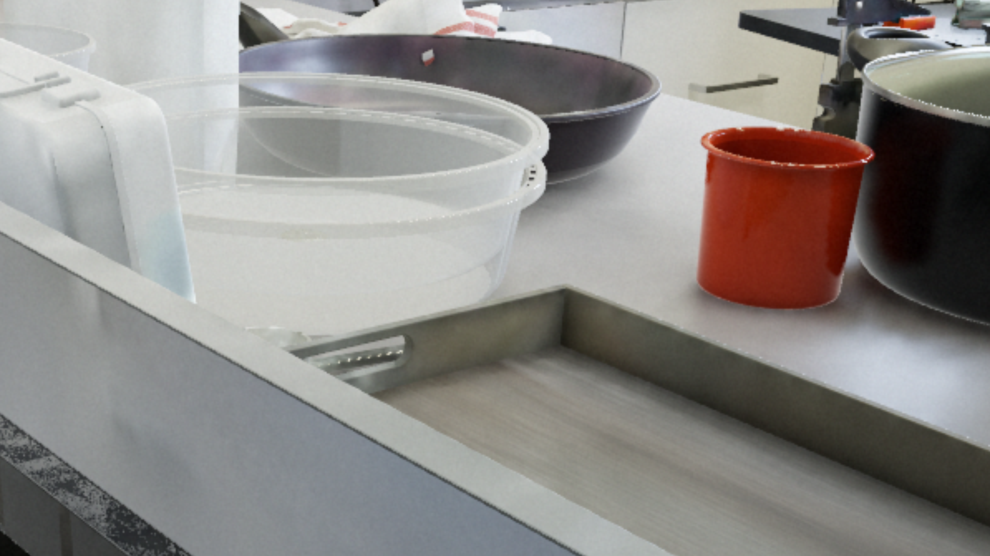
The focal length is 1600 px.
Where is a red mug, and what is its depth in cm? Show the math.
Position in the image: (778, 221)
Edges: (701, 212), (853, 223)
Apparent size = sqrt((853 - 701)^2 + (223 - 212)^2) = 152 px
True size: about 8.0 cm
Depth = focal length * true size / apparent size = 1600 * 8.0 / 152 = 84.2 cm
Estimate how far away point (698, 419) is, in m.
0.705
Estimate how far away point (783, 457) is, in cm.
67.0
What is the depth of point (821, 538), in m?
0.602
